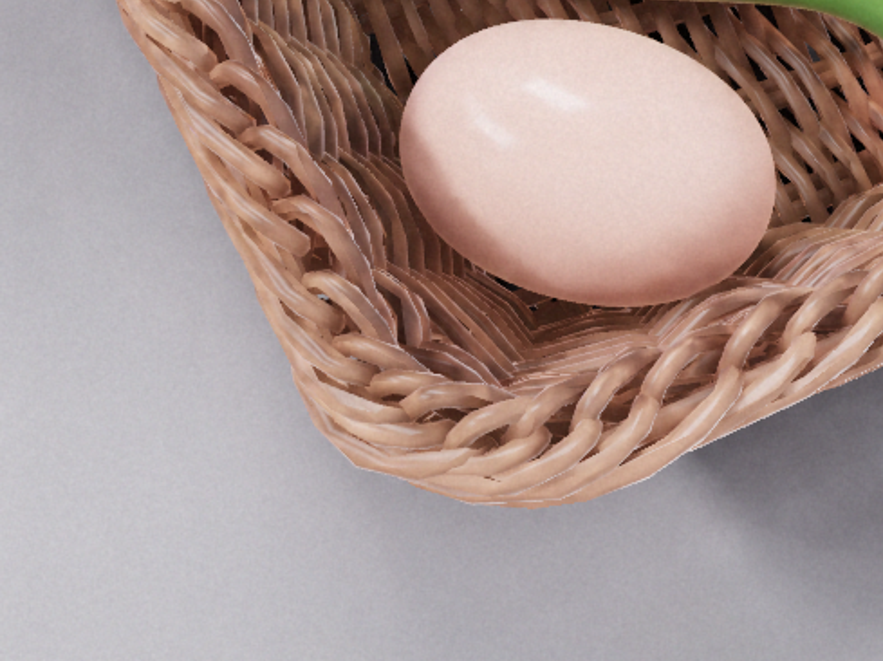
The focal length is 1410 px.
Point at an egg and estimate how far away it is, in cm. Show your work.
Position in the image: (584, 121)
Edges: (406, 103), (768, 223)
Apparent size = √((768 − 406)² + (223 − 103)²) = 381 px
Real size ≈ 5.6 cm
Depth = focal length × real size ÷ apparent size = 1410 × 5.6 ÷ 381 = 20.7 cm
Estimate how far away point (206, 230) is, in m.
0.25
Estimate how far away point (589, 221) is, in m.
0.20
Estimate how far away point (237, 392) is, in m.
0.24
